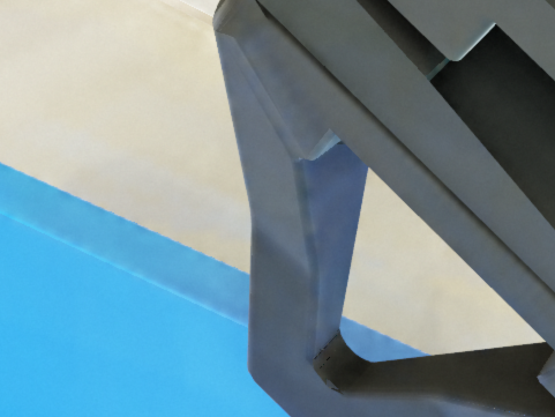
(1) Does the point at (377, 80) sit beyond the 10 cm mark from the camera?
[A] No
[B] Yes
Solution: [B] Yes
(2) Give me the direct distance from the point at (520, 191) to the point at (180, 400).
[A] 24 cm
[B] 14 cm
[C] 40 cm
[D] 9 cm
Solution: [B] 14 cm
(3) Give me the depth of the point at (29, 99).
[A] 29 cm
[B] 18 cm
[C] 46 cm
[D] 75 cm
Solution: [C] 46 cm
